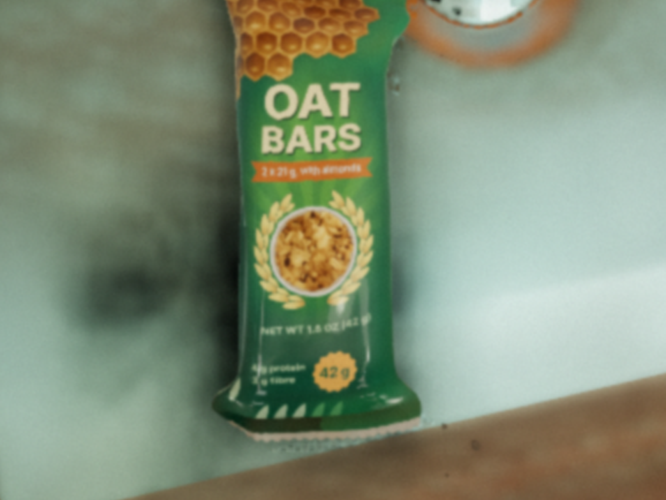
Checking: how far is the green bar at (306, 334) from my camera right now? Reply in plain English.
=> Depth: 269 mm.
Tell me the distance between the spot at (541, 257) and the green bar at (306, 334). Reply in plain English.
=> 76 mm
For this image, determine the depth of the spot at (136, 142). Reply in plain English.
=> The depth is 286 mm.
what is distance of the spot at (405, 318) to the camera
Reply in plain English.
=> Roughly 295 mm from the viewpoint.
Let me know the depth of the spot at (513, 486). Reply in plain English.
=> Somewhere near 295 mm.
Work out how far the spot at (41, 421) is from the camera's viewpoint. Reply in plain English.
=> Maybe 287 mm.
What distance is the spot at (649, 189) from the camera at? Reply in plain English.
=> It's 301 mm away.
I need to know if the spot at (541, 257) is closer than 400 mm to the camera. (Y/N)
=> Y
